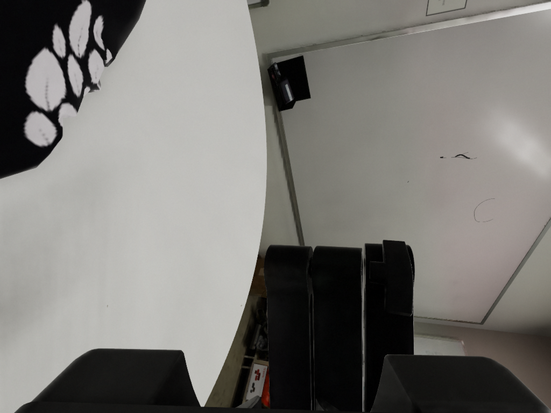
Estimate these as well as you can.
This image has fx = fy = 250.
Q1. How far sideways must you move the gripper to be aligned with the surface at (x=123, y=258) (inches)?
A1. left 6.3 in

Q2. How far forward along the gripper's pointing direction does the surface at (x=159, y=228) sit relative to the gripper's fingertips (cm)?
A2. 16.3 cm

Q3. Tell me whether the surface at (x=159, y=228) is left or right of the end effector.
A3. left

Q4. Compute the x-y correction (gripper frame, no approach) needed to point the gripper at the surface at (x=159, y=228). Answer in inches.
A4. left 5.9 in, then up 1.7 in

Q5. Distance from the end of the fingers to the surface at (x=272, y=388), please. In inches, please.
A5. 0.5 in

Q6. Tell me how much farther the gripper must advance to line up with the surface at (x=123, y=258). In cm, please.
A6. 11.3 cm

